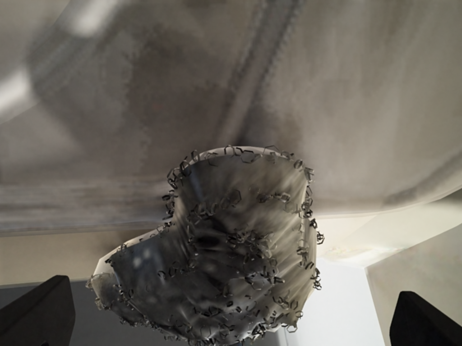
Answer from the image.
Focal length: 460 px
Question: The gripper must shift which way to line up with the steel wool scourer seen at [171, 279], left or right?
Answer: left

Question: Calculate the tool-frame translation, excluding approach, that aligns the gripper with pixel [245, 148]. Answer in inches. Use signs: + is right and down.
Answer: [0.1, -1.3]

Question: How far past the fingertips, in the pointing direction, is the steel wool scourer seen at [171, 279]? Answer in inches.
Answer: 0.9

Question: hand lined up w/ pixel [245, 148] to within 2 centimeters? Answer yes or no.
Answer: No.

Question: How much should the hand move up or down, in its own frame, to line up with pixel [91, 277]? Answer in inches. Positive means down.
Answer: 1.8

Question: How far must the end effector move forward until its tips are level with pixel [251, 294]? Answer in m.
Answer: 0.017

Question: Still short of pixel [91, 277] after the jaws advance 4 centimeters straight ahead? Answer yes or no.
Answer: Yes.

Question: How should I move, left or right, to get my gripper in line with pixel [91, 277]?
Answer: left

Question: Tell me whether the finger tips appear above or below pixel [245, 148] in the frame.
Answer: Below.

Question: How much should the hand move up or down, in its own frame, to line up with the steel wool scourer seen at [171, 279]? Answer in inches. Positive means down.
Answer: 0.5

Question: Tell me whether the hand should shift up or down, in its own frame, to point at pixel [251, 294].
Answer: down

